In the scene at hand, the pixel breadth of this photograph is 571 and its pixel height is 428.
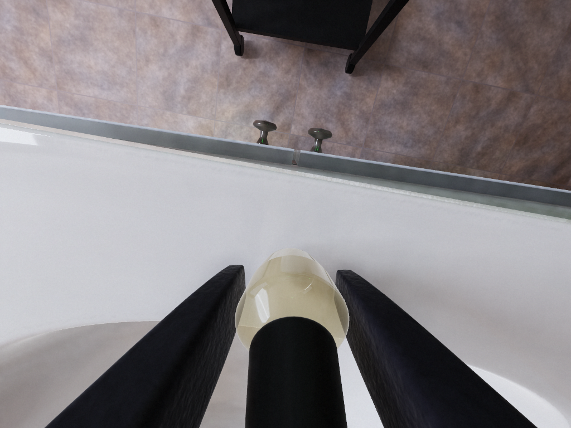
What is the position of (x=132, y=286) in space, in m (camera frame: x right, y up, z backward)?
(-0.069, -0.033, -0.097)

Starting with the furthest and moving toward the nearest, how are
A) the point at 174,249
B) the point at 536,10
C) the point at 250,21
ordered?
the point at 536,10, the point at 250,21, the point at 174,249

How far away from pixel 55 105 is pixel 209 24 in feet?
2.218

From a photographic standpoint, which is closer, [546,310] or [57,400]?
[546,310]

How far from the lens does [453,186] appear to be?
214 millimetres

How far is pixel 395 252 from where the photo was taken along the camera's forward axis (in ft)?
0.303

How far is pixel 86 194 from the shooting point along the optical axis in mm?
85

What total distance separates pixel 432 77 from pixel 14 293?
3.661 ft

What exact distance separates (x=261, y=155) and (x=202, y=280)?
143mm

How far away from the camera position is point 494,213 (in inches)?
3.38

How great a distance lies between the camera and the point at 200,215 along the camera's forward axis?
0.088 meters

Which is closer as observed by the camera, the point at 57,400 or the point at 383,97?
the point at 57,400

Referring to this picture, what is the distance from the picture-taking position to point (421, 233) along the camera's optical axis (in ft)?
0.292

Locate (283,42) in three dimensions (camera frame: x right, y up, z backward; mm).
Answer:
(-7, 615, -770)

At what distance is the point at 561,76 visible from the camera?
0.799 meters

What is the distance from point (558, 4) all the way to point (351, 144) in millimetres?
813

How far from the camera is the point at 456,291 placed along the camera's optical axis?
0.098 m
